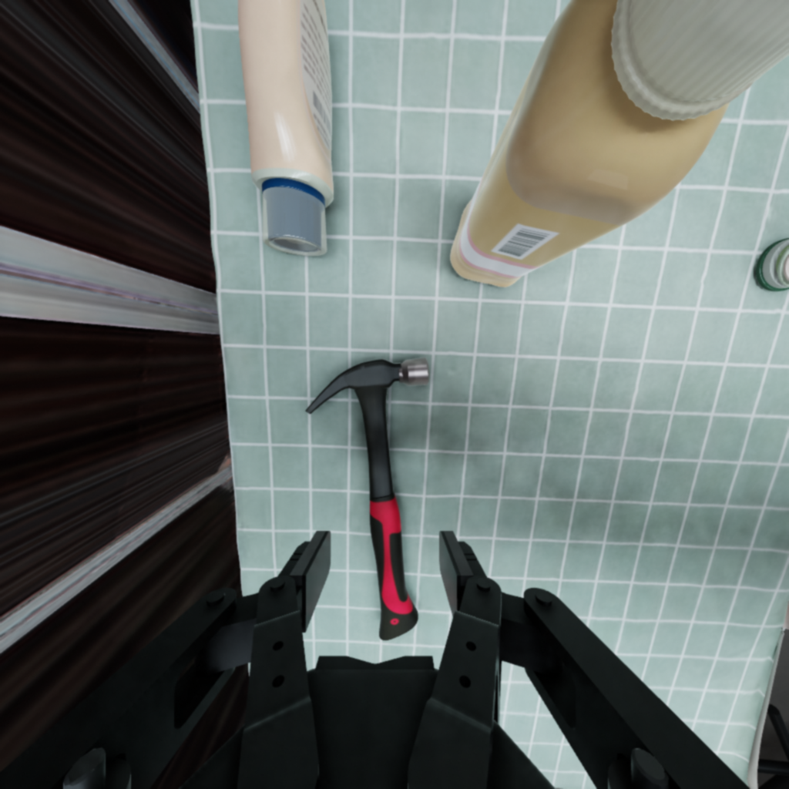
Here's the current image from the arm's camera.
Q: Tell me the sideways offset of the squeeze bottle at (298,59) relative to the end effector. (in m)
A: left by 0.049 metres
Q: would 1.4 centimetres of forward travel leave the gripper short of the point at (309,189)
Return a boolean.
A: true
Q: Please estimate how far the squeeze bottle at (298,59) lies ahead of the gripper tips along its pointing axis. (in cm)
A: roughly 0.6 centimetres
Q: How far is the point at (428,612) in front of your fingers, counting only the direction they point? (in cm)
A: roughly 14.9 centimetres
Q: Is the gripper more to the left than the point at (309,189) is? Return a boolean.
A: false
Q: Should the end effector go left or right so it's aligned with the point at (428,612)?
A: right
